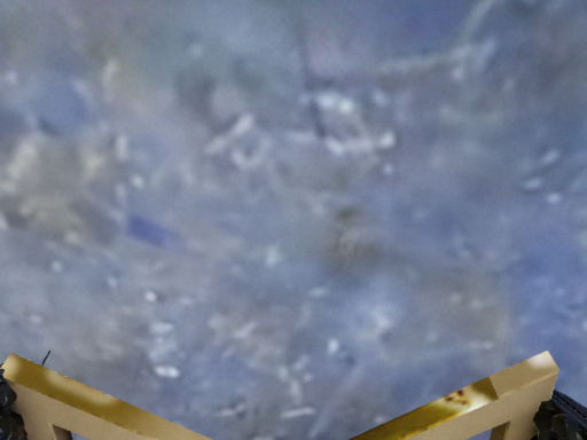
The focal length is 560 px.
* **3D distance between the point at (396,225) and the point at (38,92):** 3 inches
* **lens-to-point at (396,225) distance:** 4 inches
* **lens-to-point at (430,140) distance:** 4 inches
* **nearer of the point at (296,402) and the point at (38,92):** The point at (38,92)
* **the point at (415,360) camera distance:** 5 inches
